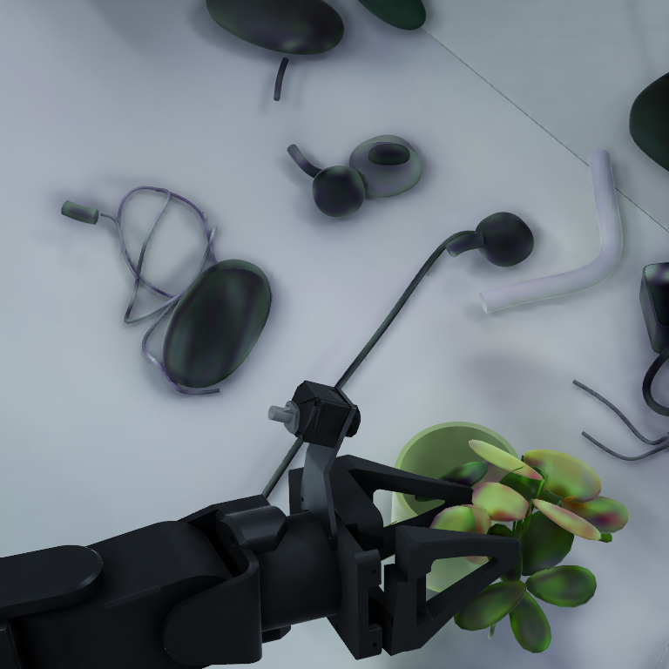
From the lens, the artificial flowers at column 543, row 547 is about 1170 mm away.
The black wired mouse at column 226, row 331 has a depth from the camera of 1459 mm.
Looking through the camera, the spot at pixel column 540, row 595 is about 1174 mm away.
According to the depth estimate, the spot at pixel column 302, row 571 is 1104 mm from the camera.
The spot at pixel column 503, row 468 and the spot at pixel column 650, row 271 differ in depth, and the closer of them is the spot at pixel column 503, row 468.
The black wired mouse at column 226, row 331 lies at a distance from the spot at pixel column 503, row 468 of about 343 mm.
